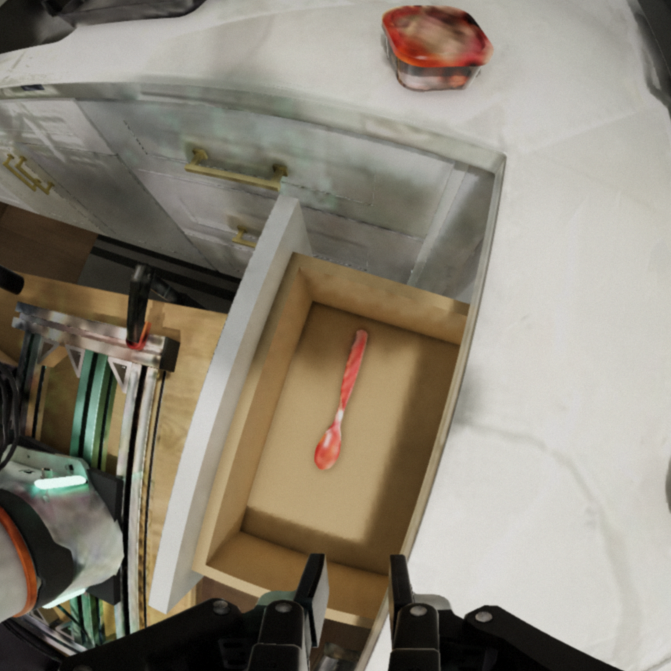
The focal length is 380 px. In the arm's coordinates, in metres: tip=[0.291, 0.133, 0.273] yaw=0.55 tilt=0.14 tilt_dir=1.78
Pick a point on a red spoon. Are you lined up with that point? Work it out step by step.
Red spoon: pixel (321, 457)
Going straight down, the gripper lands at: (355, 468)
Gap right in the image ≈ -0.038 m
Gap up in the image ≈ 0.014 m
Image right, in the arm's axes = (cos(yaw), sin(yaw)) = (cos(0.55), sin(0.55)) = (0.853, 0.523)
Image up, in the arm's axes = (-sin(yaw), cos(yaw)) = (-0.523, 0.853)
Move = gap right * image right + gap up * image up = -0.038 * (0.853, 0.523) + 0.014 * (-0.523, 0.853) = (-0.040, -0.008) m
Target = tip + move = (0.291, 0.133) + (-0.040, -0.008) = (0.251, 0.125) m
Distance to move = sqrt((-0.040)^2 + (-0.008)^2) = 0.041 m
Lined up (within 0.02 m)? 0.041 >= 0.02, so no
